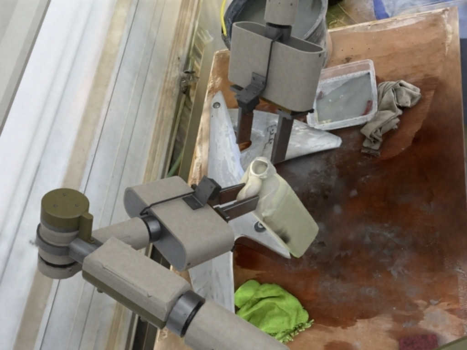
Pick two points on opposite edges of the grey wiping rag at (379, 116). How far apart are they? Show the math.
Actual size ≈ 16.3 cm
Opposite edges: (364, 136), (407, 82)
Size in the image = √((407 − 364)² + (136 − 82)²) = 69 px
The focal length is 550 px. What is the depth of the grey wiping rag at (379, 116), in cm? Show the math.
Distance = focal length × actual size / size in the image = 550 × 16.3 / 69 = 129.9 cm
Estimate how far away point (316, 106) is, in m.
1.42
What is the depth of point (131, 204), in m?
0.77
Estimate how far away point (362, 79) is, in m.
1.41
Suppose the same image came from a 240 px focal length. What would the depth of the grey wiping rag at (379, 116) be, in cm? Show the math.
Distance = focal length × actual size / size in the image = 240 × 16.3 / 69 = 56.7 cm
